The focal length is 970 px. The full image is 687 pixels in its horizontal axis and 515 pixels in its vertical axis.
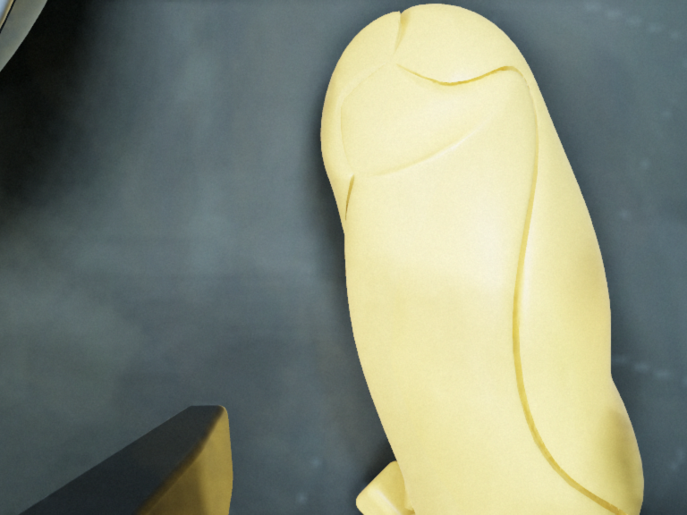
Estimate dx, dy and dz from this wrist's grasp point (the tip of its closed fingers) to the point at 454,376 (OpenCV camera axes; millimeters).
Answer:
(0, -6, 12)

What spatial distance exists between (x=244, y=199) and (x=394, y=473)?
0.170 ft

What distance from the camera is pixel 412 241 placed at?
0.120 metres

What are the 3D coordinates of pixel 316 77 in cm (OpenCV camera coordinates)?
(-0.4, -2.7, 14.6)

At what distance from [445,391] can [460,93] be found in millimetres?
37

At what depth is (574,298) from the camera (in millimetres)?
123

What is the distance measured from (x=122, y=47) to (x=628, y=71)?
0.076 meters

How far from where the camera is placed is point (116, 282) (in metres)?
0.159

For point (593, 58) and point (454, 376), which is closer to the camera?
point (454, 376)

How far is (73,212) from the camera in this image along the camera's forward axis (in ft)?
0.509

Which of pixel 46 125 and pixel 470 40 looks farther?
pixel 46 125

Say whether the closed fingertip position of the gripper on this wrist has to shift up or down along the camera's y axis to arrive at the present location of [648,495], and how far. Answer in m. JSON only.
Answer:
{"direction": "down", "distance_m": 0.021}

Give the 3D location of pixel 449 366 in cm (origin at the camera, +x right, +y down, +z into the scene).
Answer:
(1.3, 1.4, 12.1)

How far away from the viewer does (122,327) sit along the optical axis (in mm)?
162

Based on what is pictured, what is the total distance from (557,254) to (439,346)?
19mm

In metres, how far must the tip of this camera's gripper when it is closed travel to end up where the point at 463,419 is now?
0.014

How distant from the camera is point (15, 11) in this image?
94 millimetres

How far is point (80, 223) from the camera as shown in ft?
0.511

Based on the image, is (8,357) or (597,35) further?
(8,357)

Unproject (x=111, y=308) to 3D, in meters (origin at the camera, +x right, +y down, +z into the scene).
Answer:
(-0.038, 0.009, 0.161)

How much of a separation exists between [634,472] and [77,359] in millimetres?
92

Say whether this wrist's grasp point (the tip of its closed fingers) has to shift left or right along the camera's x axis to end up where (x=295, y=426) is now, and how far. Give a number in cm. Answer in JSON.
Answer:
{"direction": "left", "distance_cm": 2.2}

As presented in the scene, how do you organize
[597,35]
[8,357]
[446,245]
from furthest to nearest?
[8,357], [597,35], [446,245]

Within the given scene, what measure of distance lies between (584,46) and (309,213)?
4.9 centimetres

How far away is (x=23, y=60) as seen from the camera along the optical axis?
147 mm

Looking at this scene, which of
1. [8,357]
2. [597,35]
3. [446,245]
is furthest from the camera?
[8,357]

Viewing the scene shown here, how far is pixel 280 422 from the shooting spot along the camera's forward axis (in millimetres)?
168
